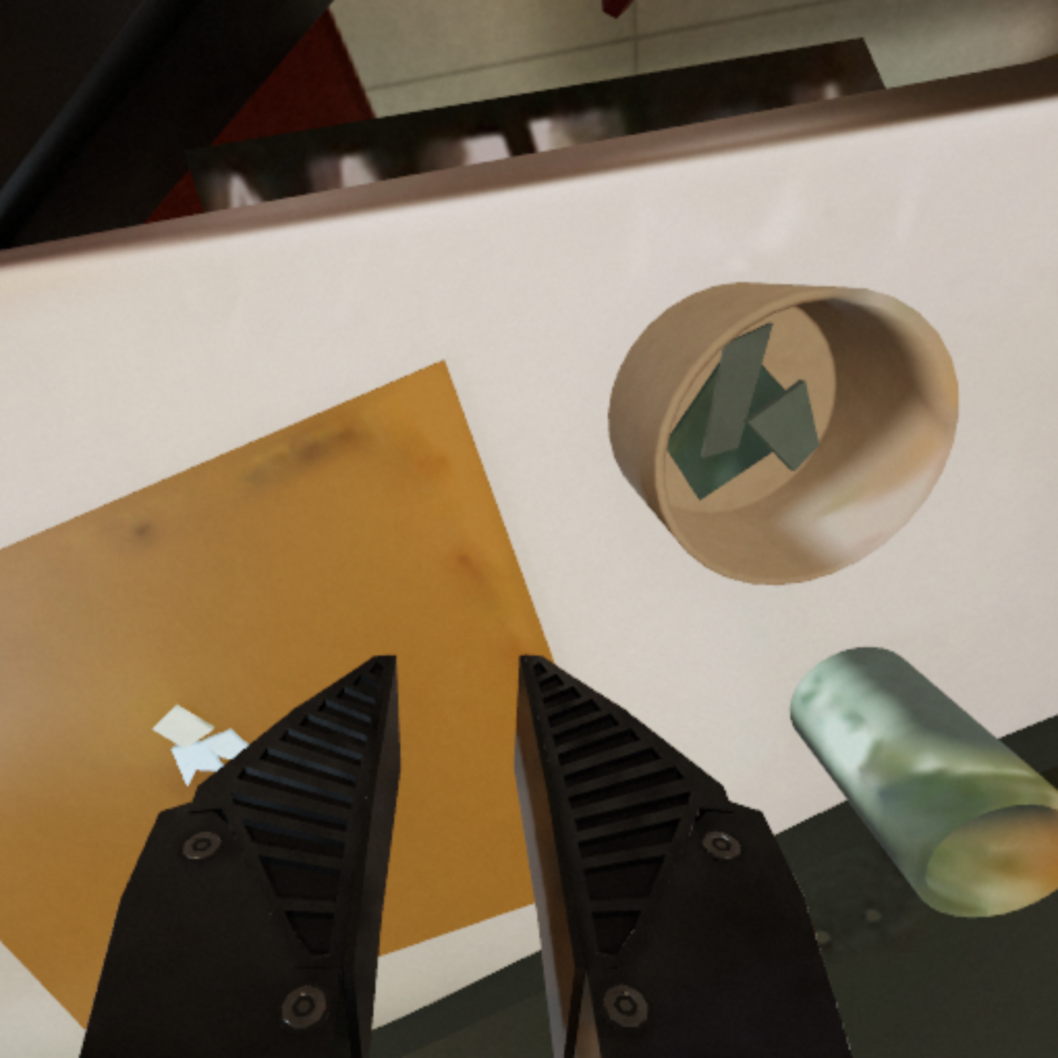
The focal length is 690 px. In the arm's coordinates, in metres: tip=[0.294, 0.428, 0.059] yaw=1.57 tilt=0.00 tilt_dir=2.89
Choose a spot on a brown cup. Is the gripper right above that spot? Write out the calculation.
Brown cup: pixel (909, 420)
Spot straight below the gripper: (455, 581)
Offset right in the picture ≈ 0.095 m
Offset up in the picture ≈ 0.051 m
Picture right, in the arm's axes = (cos(yaw), sin(yaw)) = (cos(1.57), sin(1.57)) = (0.001, 1.000)
Picture up, in the arm's axes = (-sin(yaw), cos(yaw)) = (-1.000, 0.001)
Move = offset right * picture right + offset up * picture up = 0.095 * (0.001, 1.000) + 0.051 * (-1.000, 0.001) = (-0.051, 0.095) m
New position = tip + move = (0.294, 0.428) + (-0.051, 0.095) = (0.243, 0.523) m
Length of the move = sqrt((-0.051)^2 + 0.095^2) = 0.108 m
Lined up (within 0.02 m)? 0.108 >= 0.02, so no
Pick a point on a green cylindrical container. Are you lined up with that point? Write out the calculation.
Green cylindrical container: pixel (859, 731)
Spot straight below the gripper: (455, 581)
Offset right in the picture ≈ 0.108 m
Offset up in the picture ≈ -0.030 m
Picture right, in the arm's axes = (cos(yaw), sin(yaw)) = (cos(1.57), sin(1.57)) = (0.001, 1.000)
Picture up, in the arm's axes = (-sin(yaw), cos(yaw)) = (-1.000, 0.001)
Move = offset right * picture right + offset up * picture up = 0.108 * (0.001, 1.000) + (-0.030) * (-1.000, 0.001) = (0.030, 0.108) m
New position = tip + move = (0.294, 0.428) + (0.030, 0.108) = (0.324, 0.536) m
Length of the move = sqrt(0.030^2 + 0.108^2) = 0.112 m
Lined up (within 0.02 m)? 0.112 >= 0.02, so no
